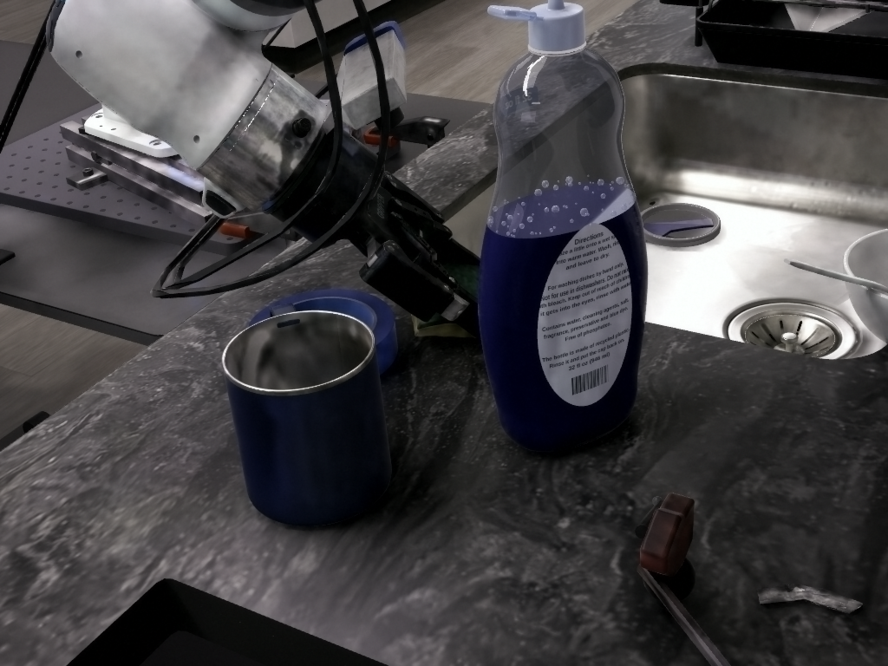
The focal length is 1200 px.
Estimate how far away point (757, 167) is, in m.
1.348
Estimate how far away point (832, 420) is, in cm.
74.6
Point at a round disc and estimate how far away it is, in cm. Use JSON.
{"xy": [673, 222], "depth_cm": 130.3}
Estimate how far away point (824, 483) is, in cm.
69.4
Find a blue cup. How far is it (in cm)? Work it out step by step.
Position in the image: (321, 363)
Opposite edges: (288, 303), (332, 523)
Apparent span = sqrt((332 - 288)**2 + (523 - 303)**2) = 224 px
True span ~ 13.7 cm
Depth = focal length * true span / apparent span = 1200 * 13.7 / 224 = 73.4 cm
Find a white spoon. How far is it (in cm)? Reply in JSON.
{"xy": [867, 284], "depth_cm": 76.2}
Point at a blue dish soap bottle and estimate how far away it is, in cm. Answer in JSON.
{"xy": [587, 227], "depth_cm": 66.4}
